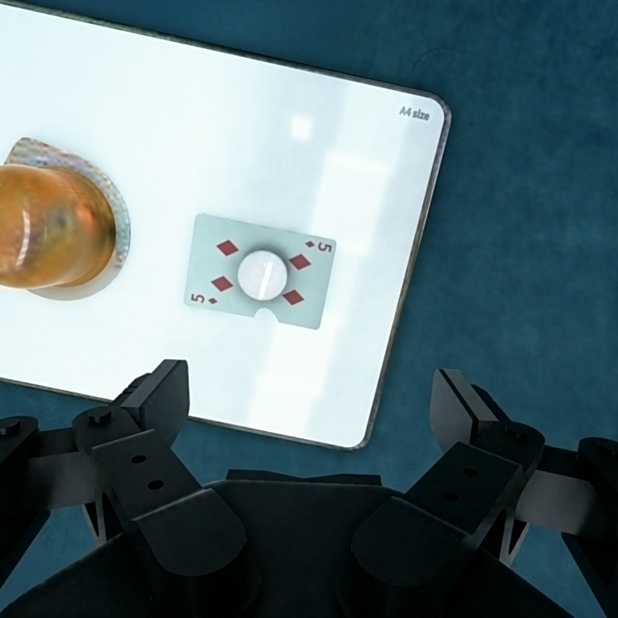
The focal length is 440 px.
* **the orange jelly cup @ column 78, row 251 z distance from camera:** 23.2 cm.
* **the point at column 276, row 346 or the point at column 349, row 535 farther away:** The point at column 276, row 346.
* **lens-to-white board @ column 309, row 141 distance:** 24.9 cm.
* **the point at column 501, row 429-the point at column 287, row 236 closer to camera:** The point at column 501, row 429.
